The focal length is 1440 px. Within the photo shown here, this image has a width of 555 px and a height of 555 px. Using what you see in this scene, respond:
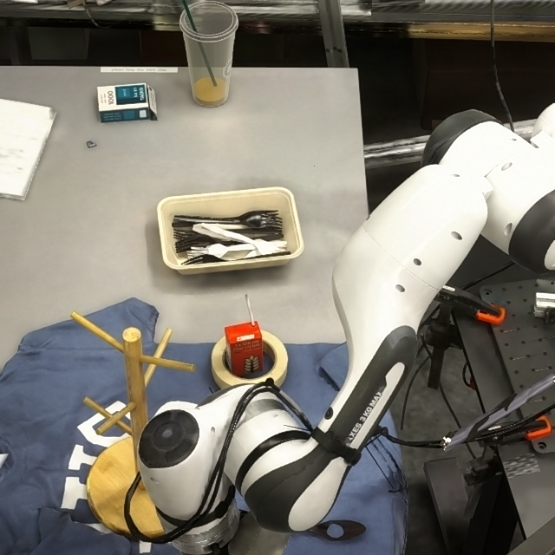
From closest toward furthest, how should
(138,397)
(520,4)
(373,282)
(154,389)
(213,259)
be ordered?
(373,282) < (138,397) < (154,389) < (213,259) < (520,4)

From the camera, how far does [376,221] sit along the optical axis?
1518 mm

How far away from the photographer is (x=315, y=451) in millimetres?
1503

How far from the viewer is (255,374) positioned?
214.1cm

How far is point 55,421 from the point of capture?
2078 millimetres

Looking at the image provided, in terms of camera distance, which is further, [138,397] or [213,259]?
[213,259]

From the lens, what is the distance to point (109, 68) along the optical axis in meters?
2.577

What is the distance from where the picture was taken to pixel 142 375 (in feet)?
5.900

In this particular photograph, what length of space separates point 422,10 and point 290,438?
137.9 cm

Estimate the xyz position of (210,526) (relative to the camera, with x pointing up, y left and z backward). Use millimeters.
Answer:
(-275, 74, -1588)

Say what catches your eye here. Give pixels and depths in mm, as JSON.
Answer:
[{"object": "beige tray", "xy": [284, 206], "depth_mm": 2324}, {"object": "black plastic fork", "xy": [200, 238], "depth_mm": 2284}, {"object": "small box", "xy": [133, 99], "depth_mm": 2493}, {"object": "clear plastic cup", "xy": [207, 56], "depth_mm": 2415}, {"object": "wooden mug tree", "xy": [105, 474], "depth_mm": 2007}]

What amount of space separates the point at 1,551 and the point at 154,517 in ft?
0.692

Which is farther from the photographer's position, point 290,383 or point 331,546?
point 290,383

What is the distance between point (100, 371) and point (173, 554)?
32.9 centimetres

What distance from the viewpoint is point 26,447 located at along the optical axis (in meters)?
2.044

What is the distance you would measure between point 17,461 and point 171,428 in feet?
1.892

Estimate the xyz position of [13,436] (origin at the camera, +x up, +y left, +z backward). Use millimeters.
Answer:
(-228, 378, -2062)

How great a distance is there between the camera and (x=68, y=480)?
2.013 metres
